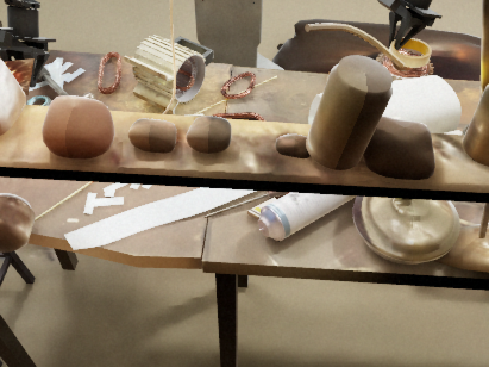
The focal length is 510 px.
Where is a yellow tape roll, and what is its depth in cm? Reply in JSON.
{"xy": [419, 62], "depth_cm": 106.5}
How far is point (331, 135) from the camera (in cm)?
65.8
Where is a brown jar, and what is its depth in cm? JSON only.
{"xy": [338, 111], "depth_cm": 62.9}
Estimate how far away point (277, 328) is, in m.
1.681
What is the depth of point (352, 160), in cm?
69.1
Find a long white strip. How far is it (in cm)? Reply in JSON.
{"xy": [181, 205], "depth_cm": 94.3}
